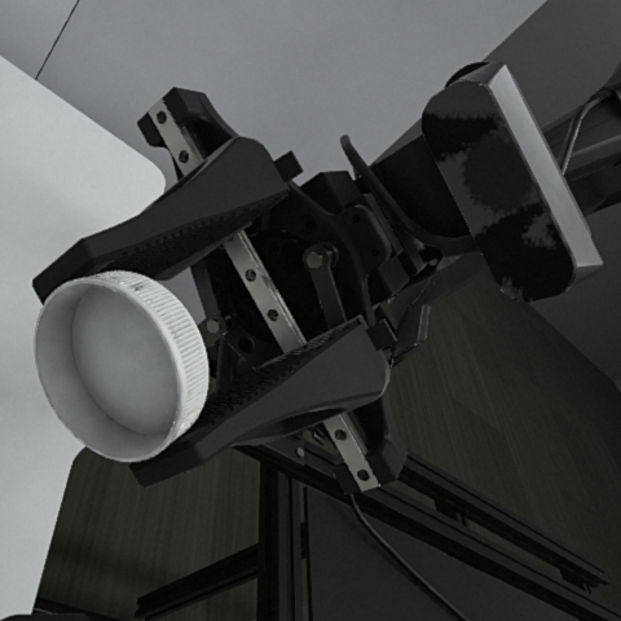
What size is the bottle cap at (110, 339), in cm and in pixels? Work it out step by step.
Actual span ~ 3.8 cm
Edges: (79, 278), (165, 448)
Span in pixels = sqrt((165 - 79)**2 + (448 - 278)**2) = 191 px
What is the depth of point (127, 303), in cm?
11.6
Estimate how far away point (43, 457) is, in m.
0.389
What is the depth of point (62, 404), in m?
0.122
